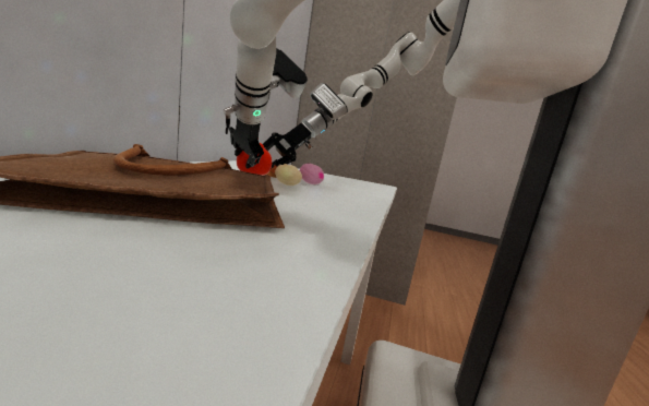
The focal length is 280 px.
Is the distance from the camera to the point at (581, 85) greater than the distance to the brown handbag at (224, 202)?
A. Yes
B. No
A.
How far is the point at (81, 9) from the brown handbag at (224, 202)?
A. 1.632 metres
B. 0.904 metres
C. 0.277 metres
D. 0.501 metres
D.
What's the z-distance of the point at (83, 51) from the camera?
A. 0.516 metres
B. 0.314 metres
A.
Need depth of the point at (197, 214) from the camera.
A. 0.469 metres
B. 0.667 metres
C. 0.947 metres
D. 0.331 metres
D.
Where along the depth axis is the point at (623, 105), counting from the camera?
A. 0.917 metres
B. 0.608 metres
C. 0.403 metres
C.
